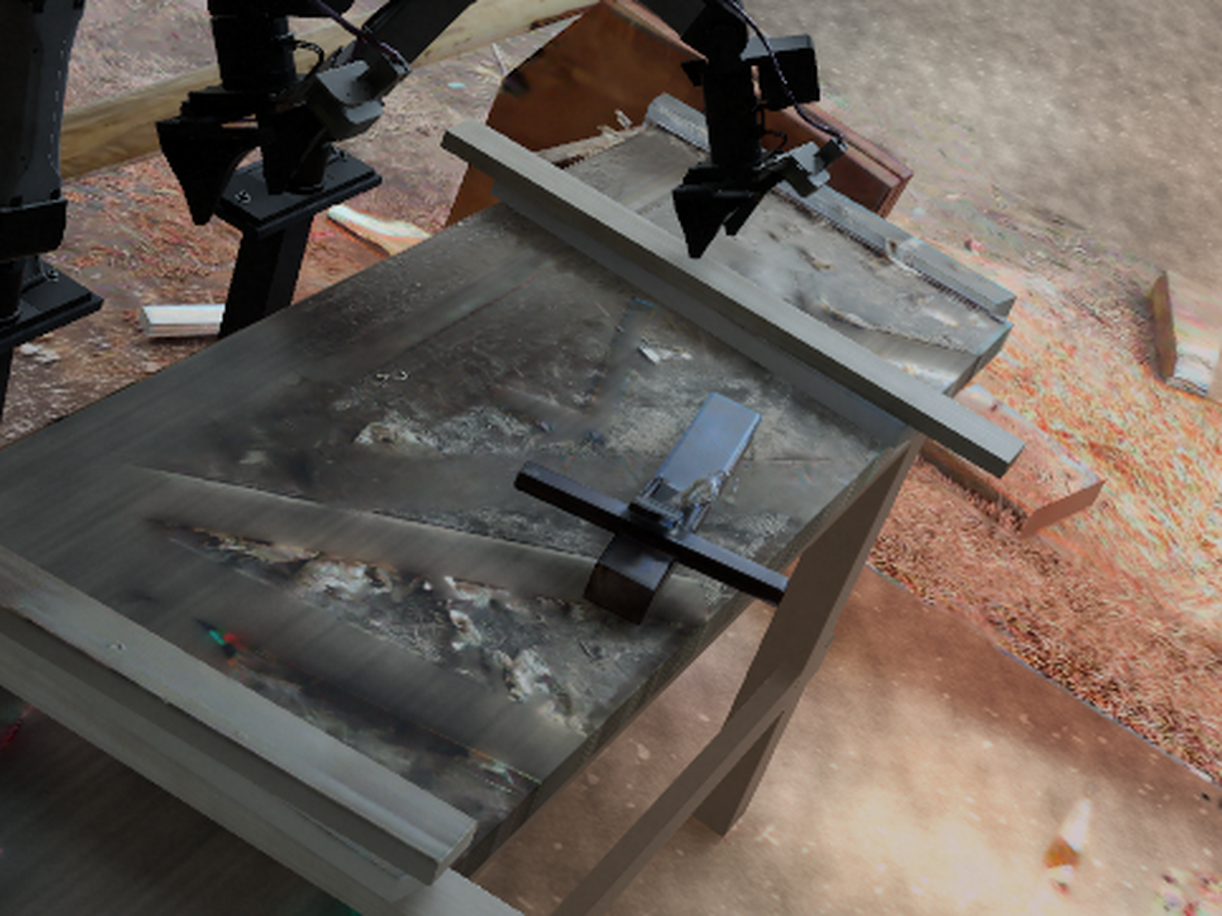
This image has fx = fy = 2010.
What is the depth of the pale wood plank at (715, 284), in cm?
234.1
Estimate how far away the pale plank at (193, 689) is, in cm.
149.5
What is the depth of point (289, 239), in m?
2.247
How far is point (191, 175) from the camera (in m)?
1.540
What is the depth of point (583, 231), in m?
2.310
